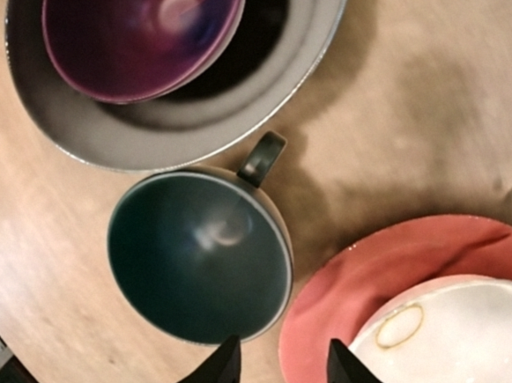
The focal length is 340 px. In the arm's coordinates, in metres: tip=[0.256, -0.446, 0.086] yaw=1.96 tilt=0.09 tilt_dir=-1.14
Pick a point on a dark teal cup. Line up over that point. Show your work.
Dark teal cup: pixel (193, 220)
Going straight down, the gripper lands at: (303, 222)
Error right in the image: about -0.073 m
Error up in the image: about -0.001 m
Image right, in the arm's axes = (cos(yaw), sin(yaw)) = (cos(1.96), sin(1.96)) = (-0.379, 0.925)
Image up, in the arm's axes = (-sin(yaw), cos(yaw)) = (-0.925, -0.379)
Move = error right * image right + error up * image up = -0.073 * (-0.379, 0.925) + (-0.001) * (-0.925, -0.379) = (0.029, -0.067) m
New position = tip + move = (0.256, -0.446) + (0.029, -0.067) = (0.285, -0.513) m
Length of the move = sqrt(0.029^2 + (-0.067)^2) = 0.073 m
Already lined up (within 0.02 m)? 0.073 >= 0.02, so no
